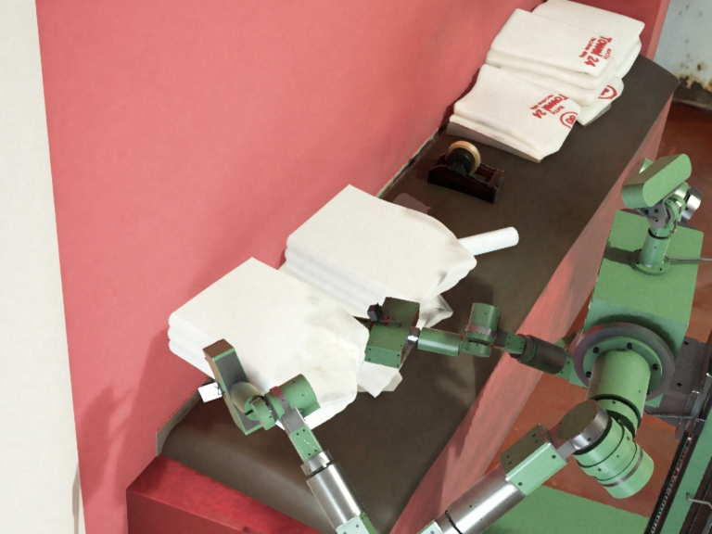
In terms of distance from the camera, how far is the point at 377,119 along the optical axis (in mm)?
2933

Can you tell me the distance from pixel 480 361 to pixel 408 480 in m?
0.41

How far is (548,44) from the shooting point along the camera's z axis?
3519mm

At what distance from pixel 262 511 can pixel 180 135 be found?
31.64 inches

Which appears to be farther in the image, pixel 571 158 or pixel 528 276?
pixel 571 158

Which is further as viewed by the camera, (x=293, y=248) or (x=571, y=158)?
(x=571, y=158)

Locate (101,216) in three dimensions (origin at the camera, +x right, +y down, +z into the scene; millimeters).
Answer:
(-417, -83, 1928)

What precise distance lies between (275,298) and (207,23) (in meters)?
0.54

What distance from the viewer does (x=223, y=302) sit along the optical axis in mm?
2232

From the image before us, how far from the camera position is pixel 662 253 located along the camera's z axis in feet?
6.61

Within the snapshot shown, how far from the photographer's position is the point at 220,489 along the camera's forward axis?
242.1 cm

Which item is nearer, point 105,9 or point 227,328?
point 105,9

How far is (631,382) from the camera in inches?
74.38

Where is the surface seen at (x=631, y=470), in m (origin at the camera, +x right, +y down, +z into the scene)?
(0.422, 0.312, 1.801)

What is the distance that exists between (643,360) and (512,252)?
1088 millimetres

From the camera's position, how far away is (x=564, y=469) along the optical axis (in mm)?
3197

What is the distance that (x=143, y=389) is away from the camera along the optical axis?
7.559 feet
